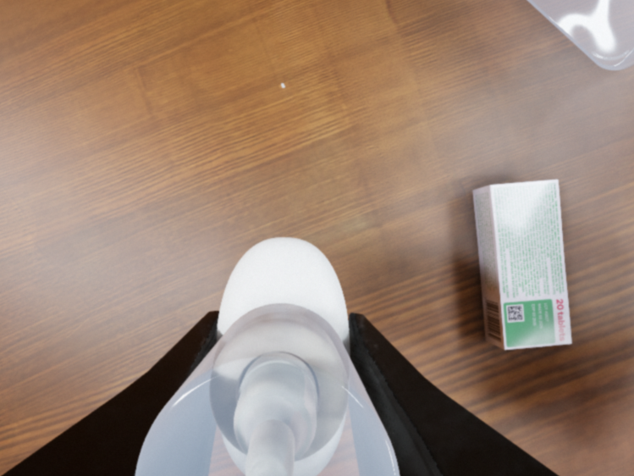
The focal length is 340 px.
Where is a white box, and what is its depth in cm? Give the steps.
Position in the image: (530, 237)
Opposite edges: (515, 183), (529, 347)
Size in the image = √((529 − 515)² + (347 − 183)²) = 165 px
True size ≈ 11.7 cm
Distance from the camera = focal length × true size ÷ size in the image = 340 × 11.7 ÷ 165 = 24.1 cm
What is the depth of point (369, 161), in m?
0.267
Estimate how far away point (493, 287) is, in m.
0.250
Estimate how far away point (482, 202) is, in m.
0.255
